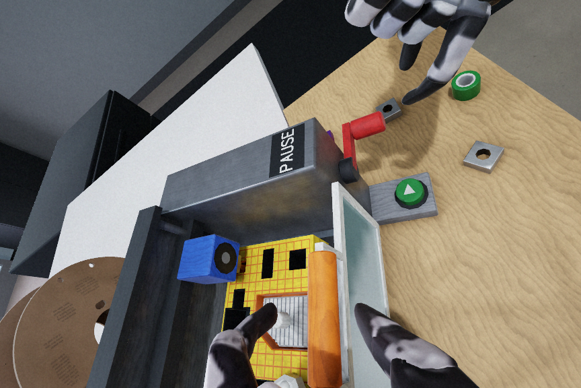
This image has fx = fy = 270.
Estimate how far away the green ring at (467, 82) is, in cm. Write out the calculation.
Real size: about 3.5 cm
Edge pixels: (466, 70), (466, 100)
Size in the image = 100 - 70 = 30 px
Depth = focal length * real size / size in the image = 270 * 3.5 / 30 = 31.5 cm
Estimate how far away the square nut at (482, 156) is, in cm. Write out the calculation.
Real size: about 3.0 cm
Edge pixels: (479, 170), (487, 143)
Size in the image = sqrt((487 - 479)^2 + (170 - 143)^2) = 28 px
Depth = focal length * real size / size in the image = 270 * 3.0 / 28 = 28.9 cm
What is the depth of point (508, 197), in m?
0.272
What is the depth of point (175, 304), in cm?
26.1
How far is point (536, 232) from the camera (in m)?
0.250
